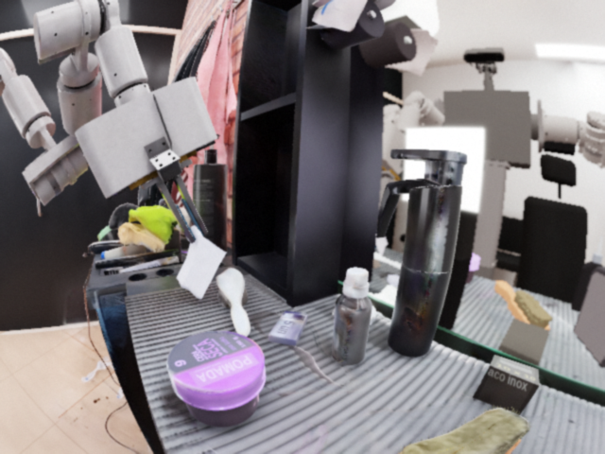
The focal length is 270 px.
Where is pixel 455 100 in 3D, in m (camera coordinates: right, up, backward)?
(0.162, 0.134, -0.232)

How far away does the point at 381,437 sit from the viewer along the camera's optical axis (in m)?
0.153

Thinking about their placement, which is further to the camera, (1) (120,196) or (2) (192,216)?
(1) (120,196)

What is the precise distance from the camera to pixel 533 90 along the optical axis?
16.2 cm

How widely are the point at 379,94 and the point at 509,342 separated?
0.329m

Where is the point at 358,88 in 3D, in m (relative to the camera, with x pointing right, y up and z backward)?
(0.078, 0.192, -0.334)

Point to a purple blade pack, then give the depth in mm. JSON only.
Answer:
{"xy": [290, 329], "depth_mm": 287}

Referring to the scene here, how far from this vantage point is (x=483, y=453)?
0.095 meters

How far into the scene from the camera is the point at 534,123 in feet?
0.556

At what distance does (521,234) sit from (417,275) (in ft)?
0.369

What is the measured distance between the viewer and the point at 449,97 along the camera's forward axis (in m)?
0.237

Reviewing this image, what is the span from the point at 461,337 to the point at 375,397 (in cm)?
12.8

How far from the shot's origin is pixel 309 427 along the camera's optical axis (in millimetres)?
166

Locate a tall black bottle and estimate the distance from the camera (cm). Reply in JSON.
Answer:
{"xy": [424, 317], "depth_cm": 23.3}

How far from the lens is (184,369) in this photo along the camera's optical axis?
0.511ft

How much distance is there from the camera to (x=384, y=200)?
0.273 m

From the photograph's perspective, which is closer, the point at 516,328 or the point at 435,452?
the point at 435,452

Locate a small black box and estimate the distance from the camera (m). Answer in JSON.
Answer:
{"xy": [515, 385], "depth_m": 0.148}

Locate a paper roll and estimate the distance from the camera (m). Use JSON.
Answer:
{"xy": [344, 23], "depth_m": 0.236}

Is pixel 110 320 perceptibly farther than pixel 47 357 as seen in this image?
No

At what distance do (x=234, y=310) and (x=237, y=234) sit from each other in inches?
8.32
